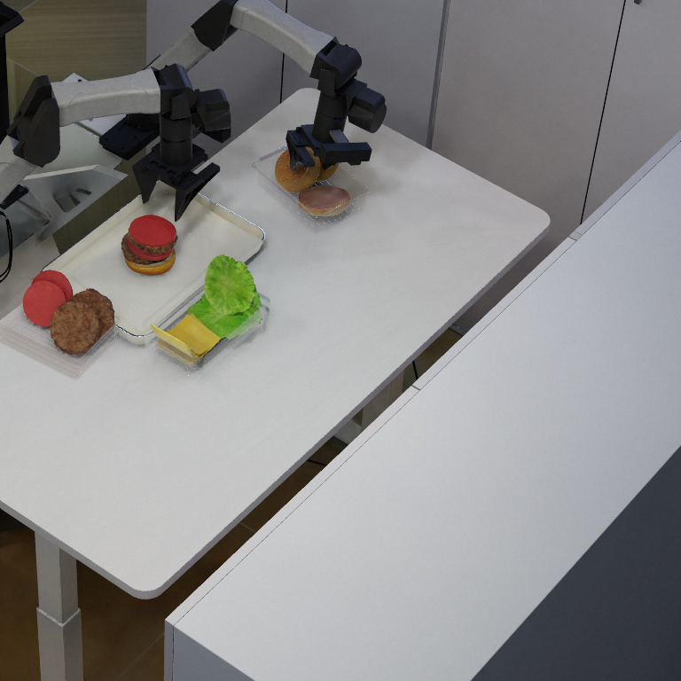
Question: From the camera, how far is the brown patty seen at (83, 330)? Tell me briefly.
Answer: Depth: 3.72 m.

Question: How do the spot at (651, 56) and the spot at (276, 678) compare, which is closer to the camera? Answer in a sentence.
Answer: The nearer one is the spot at (276, 678).

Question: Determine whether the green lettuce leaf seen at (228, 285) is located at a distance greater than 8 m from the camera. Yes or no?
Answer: no

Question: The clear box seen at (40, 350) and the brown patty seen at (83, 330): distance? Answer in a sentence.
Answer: It comes to 0.08 m.

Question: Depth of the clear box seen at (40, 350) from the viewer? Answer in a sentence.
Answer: I'd estimate 3.69 m.

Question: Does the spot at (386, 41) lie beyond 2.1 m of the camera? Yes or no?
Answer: yes

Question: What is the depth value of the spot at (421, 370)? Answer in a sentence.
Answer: The depth is 4.93 m.

